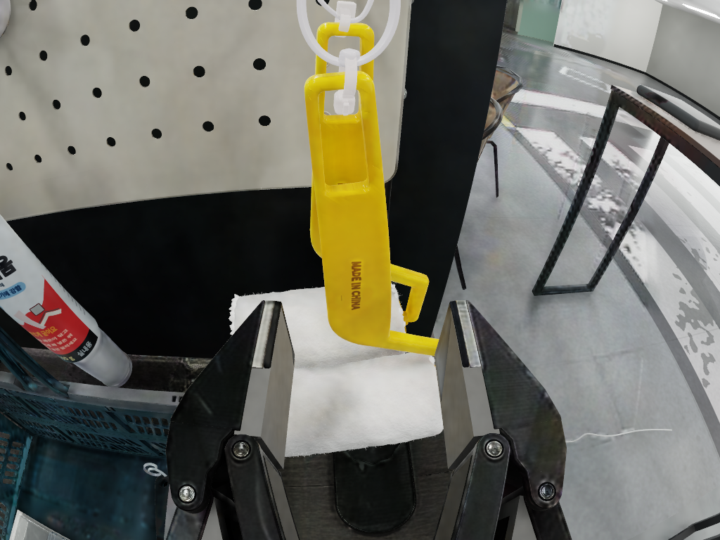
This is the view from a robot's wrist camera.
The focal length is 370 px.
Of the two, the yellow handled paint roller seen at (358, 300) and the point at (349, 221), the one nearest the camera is the point at (349, 221).
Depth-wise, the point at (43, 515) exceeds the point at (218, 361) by 6.0 inches.
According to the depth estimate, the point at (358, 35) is 3.3 inches from the camera.
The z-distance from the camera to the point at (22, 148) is 5.8 inches.
